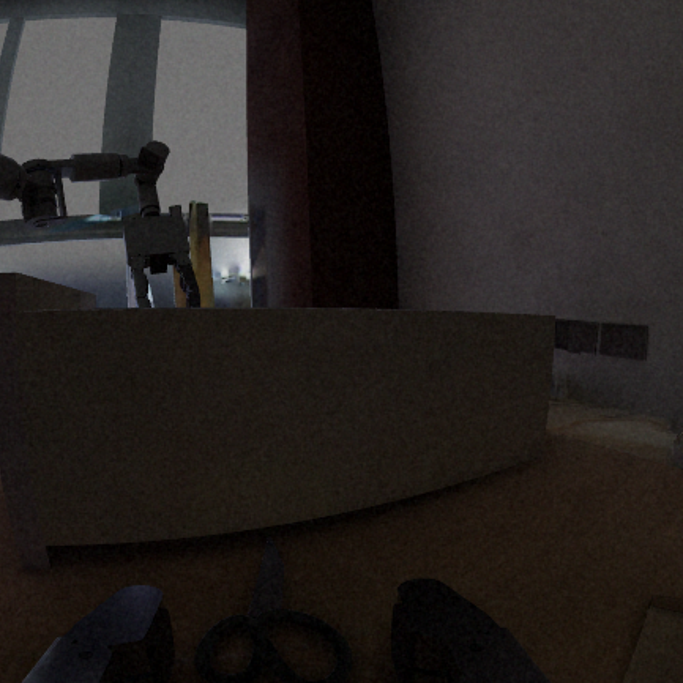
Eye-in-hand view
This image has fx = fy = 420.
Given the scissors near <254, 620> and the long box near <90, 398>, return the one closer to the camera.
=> The scissors
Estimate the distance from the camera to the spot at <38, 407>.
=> 7.3 inches
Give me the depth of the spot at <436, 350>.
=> 12.2 inches
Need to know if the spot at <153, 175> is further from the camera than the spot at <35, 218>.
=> Yes
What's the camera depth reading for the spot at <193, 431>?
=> 9.0 inches
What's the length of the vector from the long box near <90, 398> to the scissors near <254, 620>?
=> 5.9 inches
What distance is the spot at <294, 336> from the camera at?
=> 10.0 inches
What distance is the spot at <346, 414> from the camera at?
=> 10.9 inches
